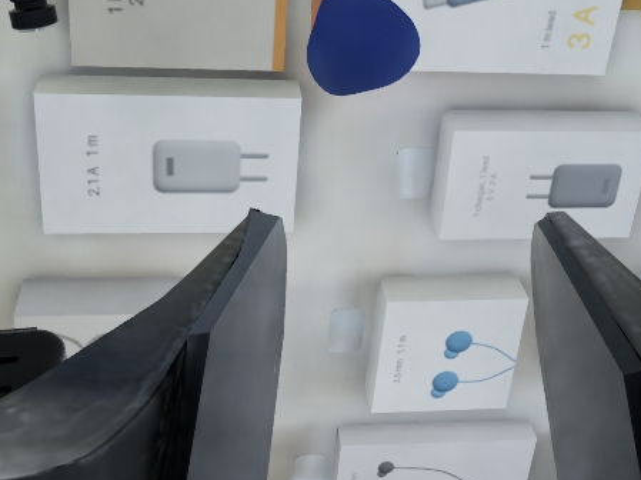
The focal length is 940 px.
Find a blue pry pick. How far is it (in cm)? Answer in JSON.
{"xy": [353, 52], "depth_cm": 22.7}
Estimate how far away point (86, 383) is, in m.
0.088
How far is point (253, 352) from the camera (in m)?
0.122
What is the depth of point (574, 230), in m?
0.133
